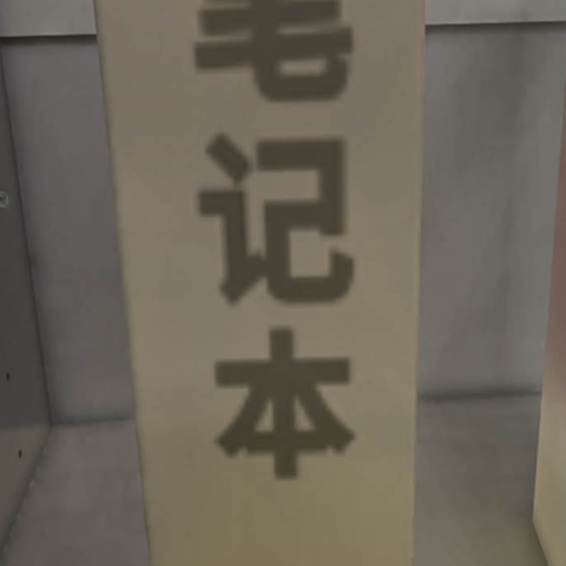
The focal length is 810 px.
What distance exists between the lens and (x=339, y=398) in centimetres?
8.7

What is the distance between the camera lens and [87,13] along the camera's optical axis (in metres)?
0.306

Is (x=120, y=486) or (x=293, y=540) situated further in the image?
(x=120, y=486)

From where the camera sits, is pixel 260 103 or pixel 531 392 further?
pixel 531 392

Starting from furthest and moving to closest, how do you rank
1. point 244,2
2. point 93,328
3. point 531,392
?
point 531,392 → point 93,328 → point 244,2

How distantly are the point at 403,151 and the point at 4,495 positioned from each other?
0.786 ft

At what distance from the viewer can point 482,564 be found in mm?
250

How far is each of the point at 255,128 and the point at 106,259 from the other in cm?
26.8

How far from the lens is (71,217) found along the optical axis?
33.2 centimetres

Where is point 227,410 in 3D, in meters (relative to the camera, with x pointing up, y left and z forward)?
(-0.014, 0.006, 0.087)

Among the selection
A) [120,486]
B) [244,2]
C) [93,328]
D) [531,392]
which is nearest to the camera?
[244,2]

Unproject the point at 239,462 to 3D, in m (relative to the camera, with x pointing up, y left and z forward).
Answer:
(-0.020, 0.005, 0.089)

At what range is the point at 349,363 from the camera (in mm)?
86

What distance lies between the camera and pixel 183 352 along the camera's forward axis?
3.37 inches

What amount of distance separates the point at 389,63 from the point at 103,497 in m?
0.253

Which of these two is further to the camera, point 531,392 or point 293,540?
point 531,392

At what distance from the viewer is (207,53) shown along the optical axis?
7.7cm

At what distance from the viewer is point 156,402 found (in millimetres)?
87

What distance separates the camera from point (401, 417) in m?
0.087

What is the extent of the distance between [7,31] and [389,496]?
27.0 cm

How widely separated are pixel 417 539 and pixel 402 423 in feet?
0.632

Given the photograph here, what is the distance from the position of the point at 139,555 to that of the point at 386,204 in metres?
0.213

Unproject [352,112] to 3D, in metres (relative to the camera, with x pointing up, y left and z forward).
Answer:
(0.016, -0.007, 0.078)
